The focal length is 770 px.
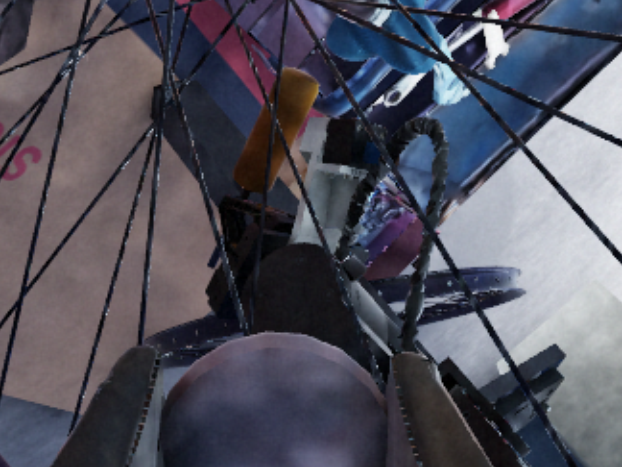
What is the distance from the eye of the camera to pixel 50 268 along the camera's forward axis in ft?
2.81

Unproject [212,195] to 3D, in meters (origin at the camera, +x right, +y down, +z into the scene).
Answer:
(-0.093, -0.037, 0.715)

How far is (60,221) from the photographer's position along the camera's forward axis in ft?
2.66

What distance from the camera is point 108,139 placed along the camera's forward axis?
0.77 m

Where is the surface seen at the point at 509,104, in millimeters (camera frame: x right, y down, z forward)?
(220, -145, 861)

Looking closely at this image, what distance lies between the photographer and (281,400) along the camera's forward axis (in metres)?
0.10

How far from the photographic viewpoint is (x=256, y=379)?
0.317ft

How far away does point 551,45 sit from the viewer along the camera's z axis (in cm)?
84.3

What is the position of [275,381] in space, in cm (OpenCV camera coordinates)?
(-0.4, 1.8, 9.7)

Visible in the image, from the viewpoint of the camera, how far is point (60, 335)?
37.66 inches

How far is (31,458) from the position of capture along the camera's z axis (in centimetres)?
114.2

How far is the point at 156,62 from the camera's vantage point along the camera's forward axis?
0.73 metres
